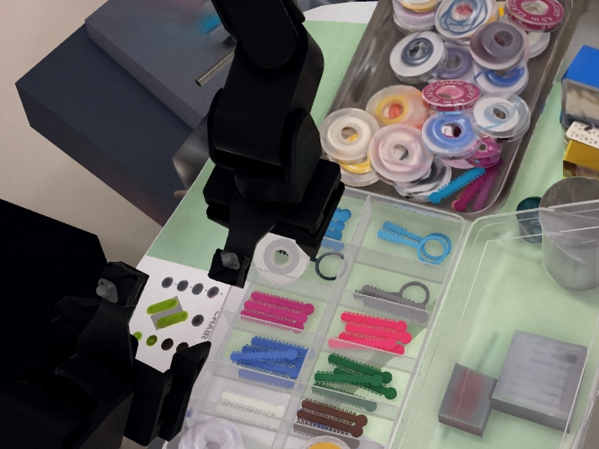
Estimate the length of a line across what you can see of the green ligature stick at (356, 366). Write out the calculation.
Actual span: about 6.0 cm
Opposite edges: (328, 357), (391, 379)
Span in pixels = sqrt((391 - 328)^2 + (379 - 357)^2) = 67 px
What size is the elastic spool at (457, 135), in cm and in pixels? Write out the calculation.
Actual span: about 5.1 cm
Opposite edges: (422, 137), (478, 135)
Span in pixels = sqrt((478 - 422)^2 + (137 - 135)^2) = 56 px
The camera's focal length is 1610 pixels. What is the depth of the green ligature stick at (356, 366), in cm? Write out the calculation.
Distance from the camera = focal length * actual span / span in pixels = 1610 * 6.0 / 67 = 144.2 cm
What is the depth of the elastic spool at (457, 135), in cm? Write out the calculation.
Distance from the camera = focal length * actual span / span in pixels = 1610 * 5.1 / 56 = 146.6 cm
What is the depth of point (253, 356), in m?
1.407
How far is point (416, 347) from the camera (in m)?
1.398
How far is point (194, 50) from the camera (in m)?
2.119
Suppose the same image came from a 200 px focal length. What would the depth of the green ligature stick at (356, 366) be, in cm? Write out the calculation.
Distance from the camera = focal length * actual span / span in pixels = 200 * 6.0 / 67 = 17.9 cm
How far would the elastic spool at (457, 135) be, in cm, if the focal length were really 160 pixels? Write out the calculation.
Distance from the camera = focal length * actual span / span in pixels = 160 * 5.1 / 56 = 14.6 cm
